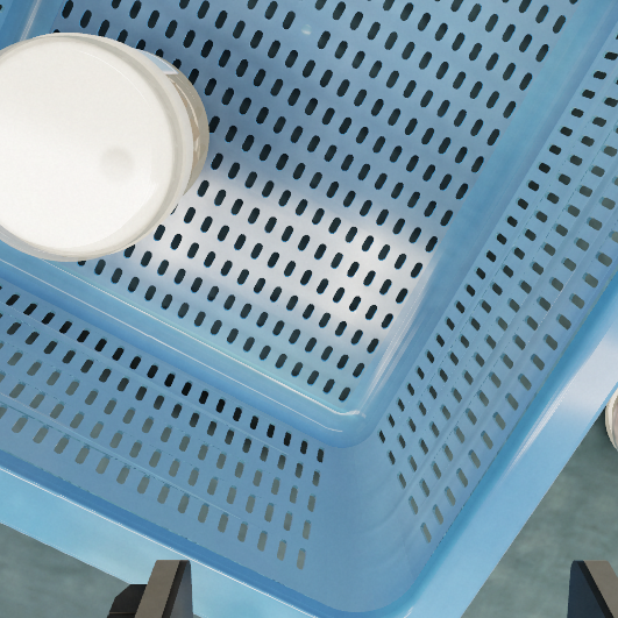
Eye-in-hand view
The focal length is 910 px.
### Fingertips to pixel (391, 381), what's the distance? A rough figure will do.
18 cm

### does the gripper need to shift right to line up with pixel (411, 461)
yes

### In the direction the gripper is pointing, how far off is pixel (411, 461)? A rough figure will do.
19 cm

